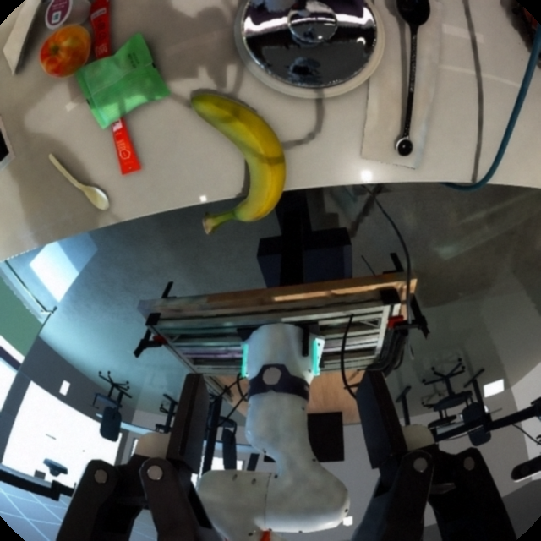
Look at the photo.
Lateral offset direction of the red yellow apple at (82, 57) relative to the TCP: left or right? Tell me briefly. -> Going by the photo, left.
gripper pushed 93mm where it points... still short of the black long spoon at (402, 144)? -> yes
The green snack packet at (123, 75), left or right of the fingertips, and how much? Tell me briefly. -> Best guess: 166mm to the left.
Give me the side offset to the red stick packet at (100, 48), measured from the fingertips. Tell me briefly. -> Probably 209mm to the left.
In the left-right direction, how far is pixel (445, 161) from the fingers? Tell me briefly. -> From here, 222mm to the right.
Give me the side offset to the cream plastic spoon at (95, 193), measured from the fingertips. Answer in a sentence. -> It's 279mm to the left.
L/R offset to the yellow banana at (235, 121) from the tips? Tell me briefly. -> Should be 41mm to the left.
